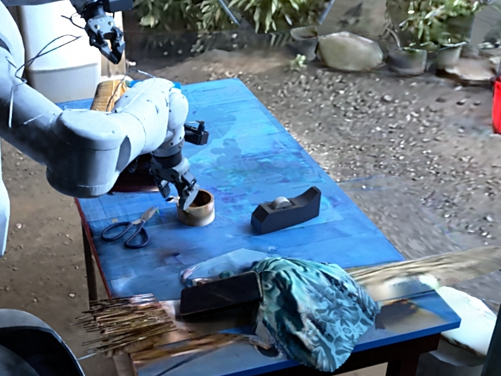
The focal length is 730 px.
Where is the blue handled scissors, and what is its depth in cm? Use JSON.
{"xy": [147, 214], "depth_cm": 164.4}
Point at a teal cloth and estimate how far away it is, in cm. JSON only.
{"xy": [316, 332], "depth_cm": 126.9}
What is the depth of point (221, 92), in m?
2.23
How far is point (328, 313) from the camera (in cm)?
130.2
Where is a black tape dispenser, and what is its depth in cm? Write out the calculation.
Location: (265, 214)
Opposite edges: (250, 223), (320, 200)
Size in pixels = √((320 − 250)² + (223 − 200)²) = 74 px
Actual size ≈ 16.5 cm
Distance = focal length × actual size / size in pixels = 730 × 16.5 / 74 = 162.8 cm
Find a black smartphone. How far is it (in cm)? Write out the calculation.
Location: (207, 295)
Opposite edges: (180, 303), (260, 286)
Size in pixels = √((260 − 180)² + (303 − 286)²) = 82 px
Actual size ≈ 15.3 cm
Distance = focal length × actual size / size in pixels = 730 × 15.3 / 82 = 136.2 cm
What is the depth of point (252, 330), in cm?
132.2
